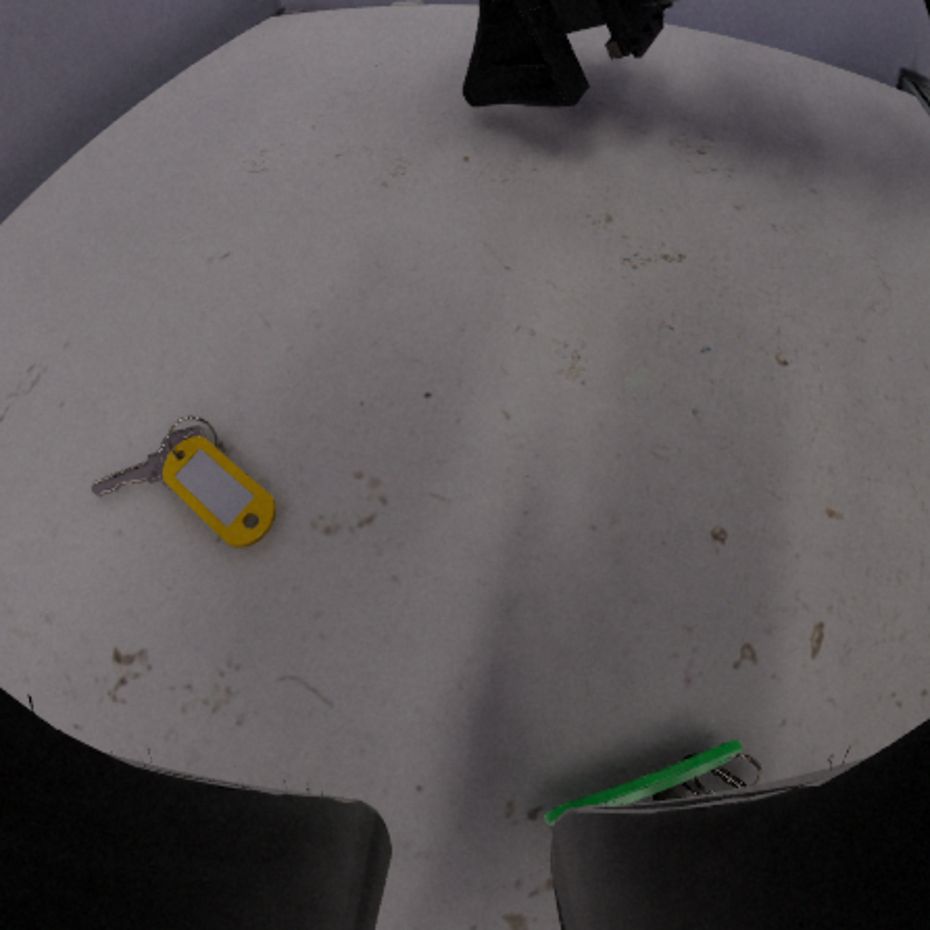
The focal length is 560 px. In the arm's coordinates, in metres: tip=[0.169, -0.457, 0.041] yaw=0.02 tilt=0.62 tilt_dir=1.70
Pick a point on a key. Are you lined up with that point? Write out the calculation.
Key: pixel (201, 480)
Spot straight below the gripper: (489, 769)
Error right in the picture ≈ -0.094 m
Error up in the picture ≈ 0.084 m
Picture right, in the arm's axes = (cos(yaw), sin(yaw)) = (cos(0.02), sin(0.02)) = (1.000, 0.020)
Picture up, in the arm's axes = (-sin(yaw), cos(yaw)) = (-0.020, 1.000)
Move = error right × picture right + error up × picture up = -0.094 × (1.000, 0.020) + 0.084 × (-0.020, 1.000) = (-0.096, 0.082) m
New position = tip + move = (0.169, -0.457) + (-0.096, 0.082) = (0.073, -0.375) m
Length of the move = √((-0.096)² + 0.082²) = 0.126 m
Lined up (within 0.02 m)? 0.126 ≥ 0.02, so no
